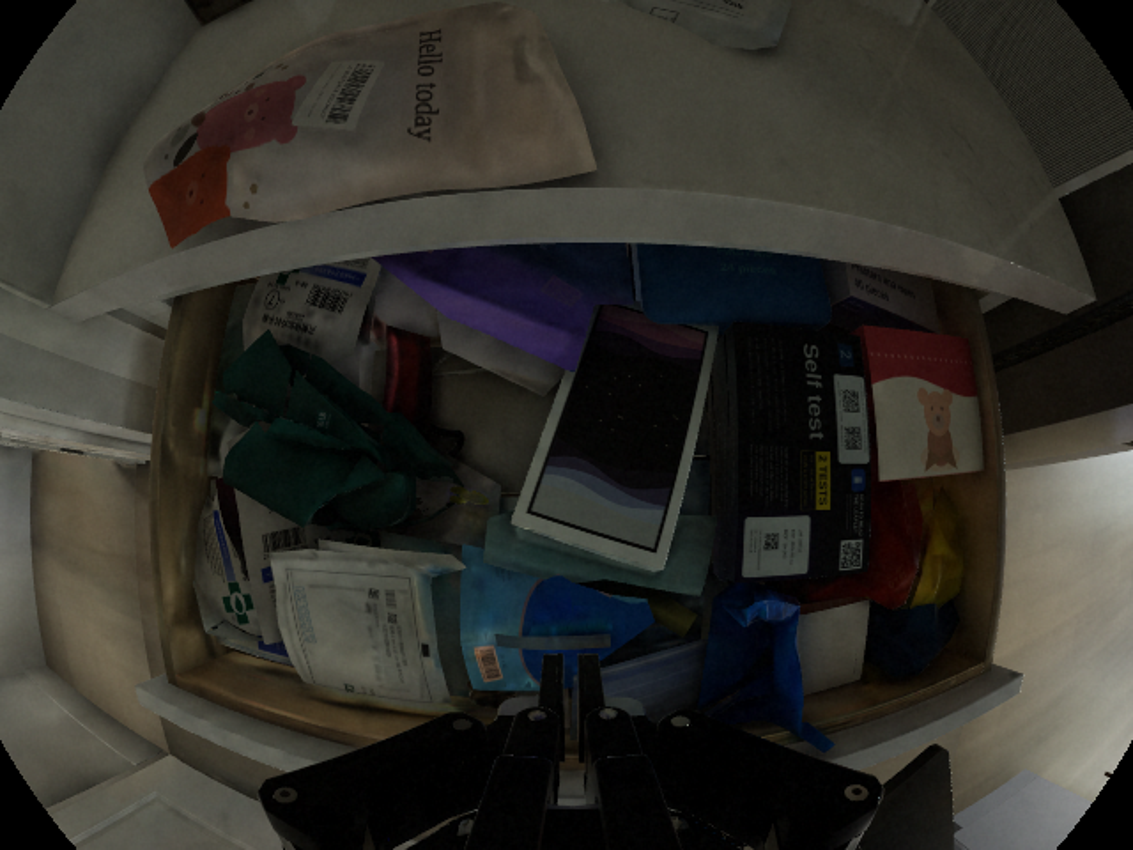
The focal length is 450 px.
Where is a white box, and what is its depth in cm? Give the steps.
Position in the image: (627, 440)
Endpoints: (552, 405), (693, 452)
Size in pixels = sqrt((693 - 552)**2 + (452 - 405)**2) = 149 px
Actual size ~ 9.5 cm
Distance = focal length * actual size / size in pixels = 450 * 9.5 / 149 = 28.7 cm
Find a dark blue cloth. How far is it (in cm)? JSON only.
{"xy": [907, 645], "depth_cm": 25.9}
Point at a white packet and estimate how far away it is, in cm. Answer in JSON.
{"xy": [393, 654], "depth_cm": 26.7}
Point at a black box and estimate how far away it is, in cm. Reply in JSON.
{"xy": [781, 493], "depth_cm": 26.8}
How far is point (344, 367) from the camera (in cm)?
32.9
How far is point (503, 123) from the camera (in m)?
0.159
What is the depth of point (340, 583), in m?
0.271
